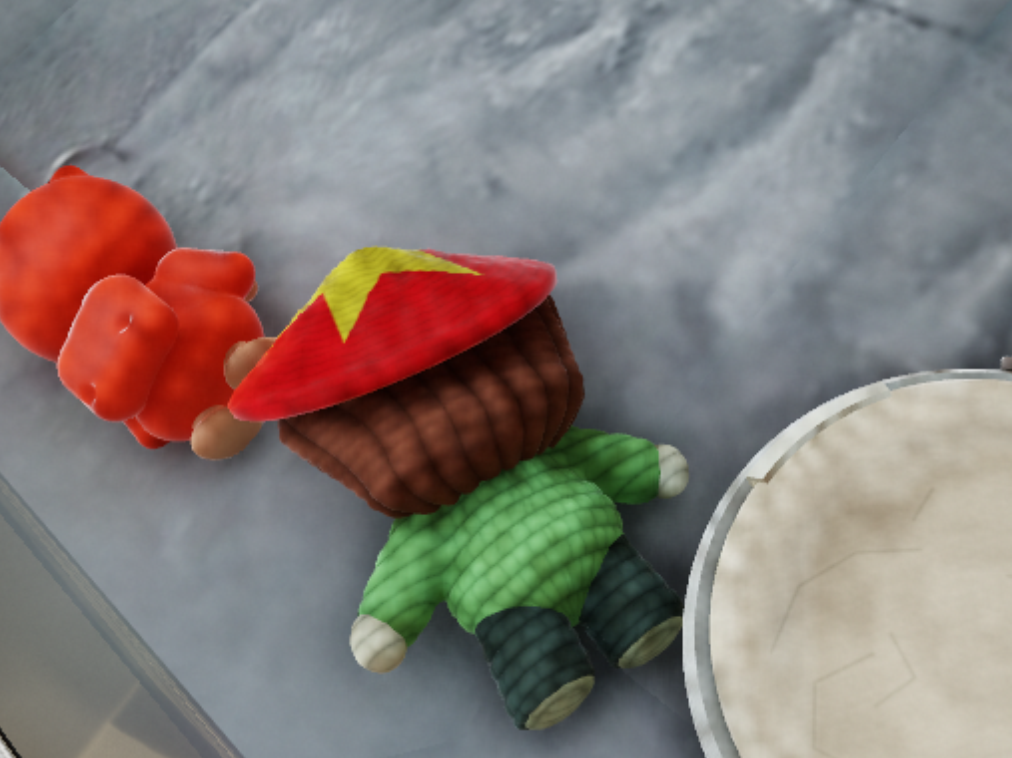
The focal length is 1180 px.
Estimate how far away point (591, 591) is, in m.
0.234
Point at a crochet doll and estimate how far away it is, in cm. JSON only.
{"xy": [348, 385], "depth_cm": 22.2}
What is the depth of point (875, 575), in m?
0.199
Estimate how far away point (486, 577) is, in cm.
22.7
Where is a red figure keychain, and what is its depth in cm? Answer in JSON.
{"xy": [180, 368], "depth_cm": 27.1}
